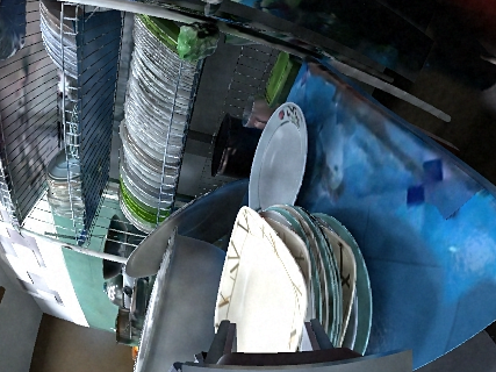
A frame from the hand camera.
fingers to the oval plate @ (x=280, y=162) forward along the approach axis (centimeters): 37.0
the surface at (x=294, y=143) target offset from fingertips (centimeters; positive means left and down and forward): [-5.3, -14.4, 32.7]
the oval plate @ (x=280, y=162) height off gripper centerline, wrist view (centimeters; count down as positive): -11.6
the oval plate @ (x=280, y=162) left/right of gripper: right
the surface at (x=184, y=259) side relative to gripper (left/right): left
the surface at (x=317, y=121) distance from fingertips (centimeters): 33.1
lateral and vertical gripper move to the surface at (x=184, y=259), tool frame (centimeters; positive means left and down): [15.7, 8.0]
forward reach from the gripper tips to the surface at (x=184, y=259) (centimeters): 39.5
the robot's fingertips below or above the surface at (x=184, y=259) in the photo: below
